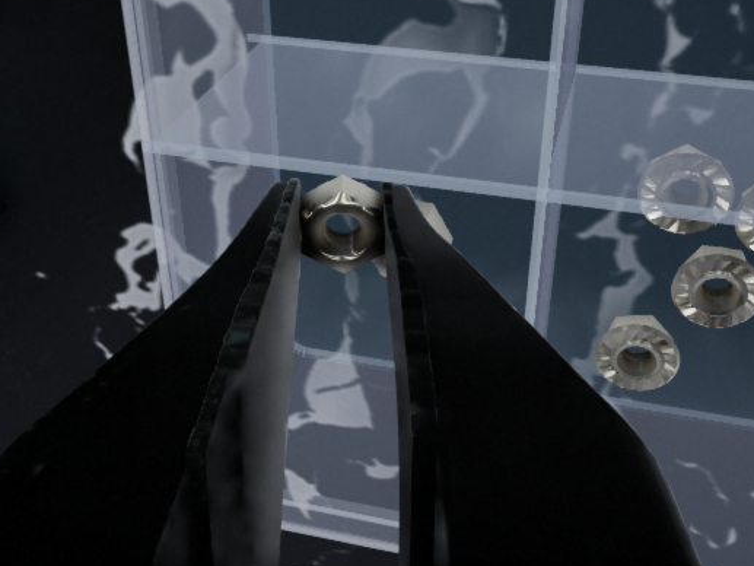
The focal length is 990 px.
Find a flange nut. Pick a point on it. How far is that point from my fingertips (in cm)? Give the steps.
Where the fingertips would meet: at (344, 270), depth ≈ 15.3 cm
Flange nut: at (614, 358), depth ≈ 16.1 cm
Forward = object depth − fingertip depth = 16.1 − 15.3 = 0.8 cm
Right of the fingertips ≈ 4.3 cm
Down from the fingertips ≈ 1.5 cm
Distance = √(forward² + right² + down²) = √(0.8² + 4.3² + 1.5²) = 4.6 cm
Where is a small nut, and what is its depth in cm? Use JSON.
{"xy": [312, 204], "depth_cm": 14.3}
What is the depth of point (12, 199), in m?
0.19
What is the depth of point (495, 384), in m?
0.10
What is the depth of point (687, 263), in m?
0.15
